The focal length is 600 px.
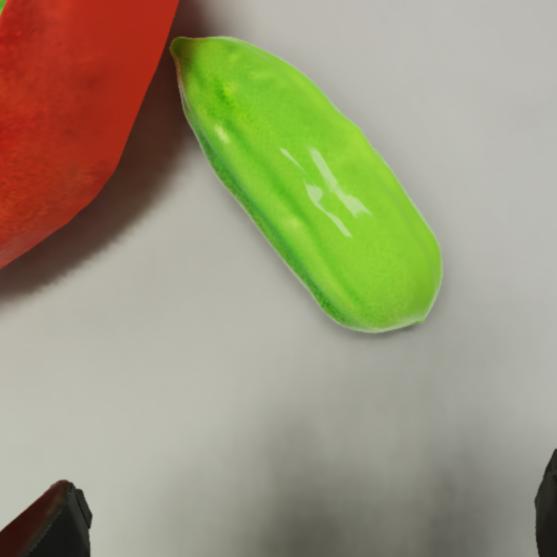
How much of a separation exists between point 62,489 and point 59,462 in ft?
0.52

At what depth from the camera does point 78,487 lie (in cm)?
23.7

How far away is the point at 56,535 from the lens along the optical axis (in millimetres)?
87

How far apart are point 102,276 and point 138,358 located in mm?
35

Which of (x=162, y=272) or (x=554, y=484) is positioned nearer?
(x=554, y=484)

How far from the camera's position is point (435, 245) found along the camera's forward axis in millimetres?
178

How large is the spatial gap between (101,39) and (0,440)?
18.4 centimetres

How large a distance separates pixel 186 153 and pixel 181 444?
113mm

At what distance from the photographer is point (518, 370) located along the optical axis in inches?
8.32

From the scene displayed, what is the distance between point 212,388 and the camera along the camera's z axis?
227mm

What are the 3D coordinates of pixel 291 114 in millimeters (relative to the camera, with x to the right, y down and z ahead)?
(4, -49, 174)

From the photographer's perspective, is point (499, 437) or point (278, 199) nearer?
point (278, 199)

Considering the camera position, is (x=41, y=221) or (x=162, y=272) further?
(x=162, y=272)

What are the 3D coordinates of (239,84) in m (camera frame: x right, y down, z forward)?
(-0.012, -0.059, 0.176)

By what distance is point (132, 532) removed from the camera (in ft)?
0.77

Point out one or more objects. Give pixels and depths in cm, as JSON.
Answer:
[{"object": "green vegetable", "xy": [327, 216], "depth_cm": 17.1}]

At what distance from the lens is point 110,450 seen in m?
0.23

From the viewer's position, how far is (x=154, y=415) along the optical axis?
0.23m
